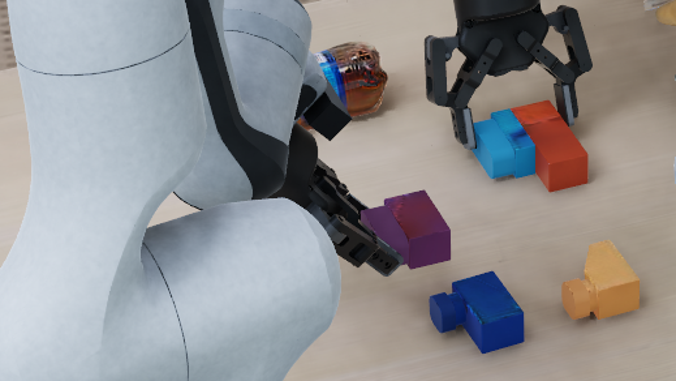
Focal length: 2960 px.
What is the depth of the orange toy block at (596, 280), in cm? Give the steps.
Physical size ≈ 6.2 cm
Edge pixels: (561, 290), (633, 271)
Size in pixels = √((633 − 561)² + (290 − 271)²) = 74 px
Distance from the camera = focal length × physical size / size in pixels = 2960 × 6.2 / 74 = 248.0 cm
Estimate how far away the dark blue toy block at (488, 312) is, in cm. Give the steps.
Physical size ≈ 7.2 cm
Edge pixels: (435, 327), (517, 304)
Size in pixels = √((517 − 435)² + (327 − 304)²) = 85 px
Distance from the camera = focal length × physical size / size in pixels = 2960 × 7.2 / 85 = 250.7 cm
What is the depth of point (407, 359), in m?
2.435
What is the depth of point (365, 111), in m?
2.694
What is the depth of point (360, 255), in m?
2.367
